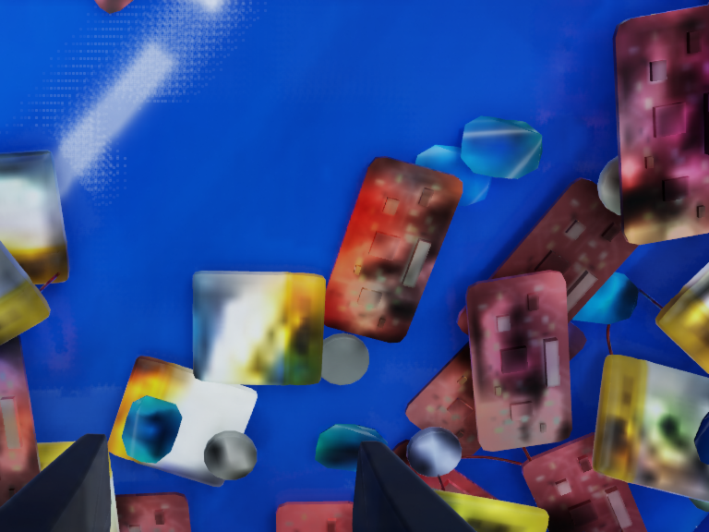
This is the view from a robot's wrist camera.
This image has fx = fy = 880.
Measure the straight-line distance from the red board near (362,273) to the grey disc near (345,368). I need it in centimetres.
About 1.9 centimetres.
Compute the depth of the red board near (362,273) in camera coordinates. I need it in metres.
About 0.157 metres.
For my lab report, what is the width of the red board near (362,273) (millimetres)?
About 17 millimetres.
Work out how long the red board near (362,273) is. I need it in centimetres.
About 3.3 centimetres.
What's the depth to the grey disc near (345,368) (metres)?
About 0.163 metres.
